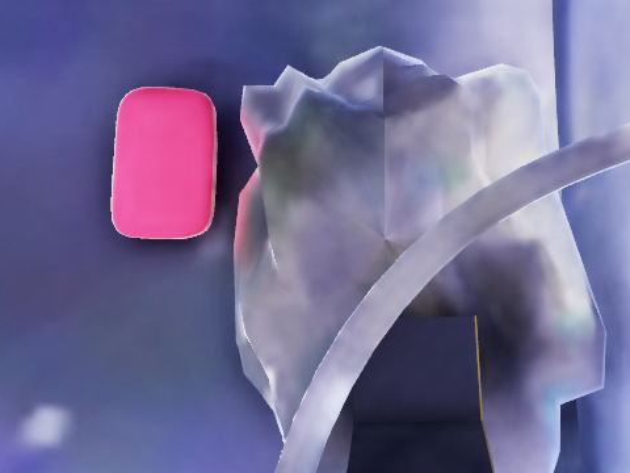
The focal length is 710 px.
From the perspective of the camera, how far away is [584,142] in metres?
0.12

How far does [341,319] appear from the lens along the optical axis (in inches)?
6.83

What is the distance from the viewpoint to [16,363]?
8.75 inches

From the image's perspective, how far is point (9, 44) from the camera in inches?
10.78

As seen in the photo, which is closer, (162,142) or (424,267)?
(424,267)

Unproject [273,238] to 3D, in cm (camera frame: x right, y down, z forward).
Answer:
(-1.0, 0.0, 17.2)

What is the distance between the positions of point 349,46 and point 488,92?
89mm

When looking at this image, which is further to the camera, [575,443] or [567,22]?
[567,22]

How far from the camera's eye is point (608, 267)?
192 mm

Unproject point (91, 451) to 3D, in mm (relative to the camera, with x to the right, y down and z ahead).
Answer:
(-64, 62, 209)

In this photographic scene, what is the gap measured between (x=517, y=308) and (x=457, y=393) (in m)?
0.03

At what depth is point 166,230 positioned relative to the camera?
0.743 feet

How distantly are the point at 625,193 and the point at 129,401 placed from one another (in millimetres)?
154

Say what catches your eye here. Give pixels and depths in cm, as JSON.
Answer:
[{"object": "plastic bag", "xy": [352, 246], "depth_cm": 17.3}]

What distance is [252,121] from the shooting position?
19.0 centimetres

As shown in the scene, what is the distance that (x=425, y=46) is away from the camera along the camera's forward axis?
254 millimetres

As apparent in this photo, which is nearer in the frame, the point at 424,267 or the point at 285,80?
the point at 424,267
